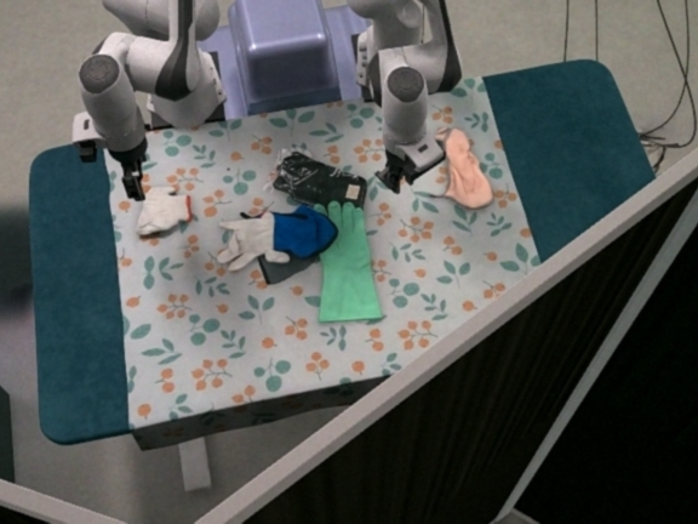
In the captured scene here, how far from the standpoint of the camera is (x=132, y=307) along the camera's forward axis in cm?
194.1

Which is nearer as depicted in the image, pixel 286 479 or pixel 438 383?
pixel 286 479

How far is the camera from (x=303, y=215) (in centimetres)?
203.6

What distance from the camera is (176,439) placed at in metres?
1.899

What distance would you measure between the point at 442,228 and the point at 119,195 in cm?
72.7

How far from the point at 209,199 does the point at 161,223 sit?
12.1cm

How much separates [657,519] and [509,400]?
35.43 inches

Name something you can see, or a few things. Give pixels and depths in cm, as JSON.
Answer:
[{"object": "black package", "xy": [305, 186], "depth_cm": 206.4}, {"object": "green rubber glove", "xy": [341, 274], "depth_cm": 196.6}, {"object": "gray cloth", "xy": [270, 274], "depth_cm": 197.2}, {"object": "white knit glove", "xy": [165, 215], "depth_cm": 202.7}, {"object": "blue cloth", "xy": [315, 238], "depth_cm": 200.0}, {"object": "pink cloth", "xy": [471, 184], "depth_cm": 206.8}]

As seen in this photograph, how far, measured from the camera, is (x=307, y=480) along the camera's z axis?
0.815 m

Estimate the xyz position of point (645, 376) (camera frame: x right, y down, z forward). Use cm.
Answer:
(46.8, 18.1, 144.4)

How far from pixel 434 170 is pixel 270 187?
0.374 metres

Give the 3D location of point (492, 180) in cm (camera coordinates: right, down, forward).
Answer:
(32.6, -18.6, 208.2)

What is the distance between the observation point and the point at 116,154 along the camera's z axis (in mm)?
1712

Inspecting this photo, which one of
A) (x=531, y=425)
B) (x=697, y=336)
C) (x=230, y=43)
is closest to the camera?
(x=697, y=336)

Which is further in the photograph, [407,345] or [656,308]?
[407,345]

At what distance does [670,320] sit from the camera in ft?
4.194

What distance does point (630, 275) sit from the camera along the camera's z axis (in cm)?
109.9

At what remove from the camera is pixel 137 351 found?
1.895 metres
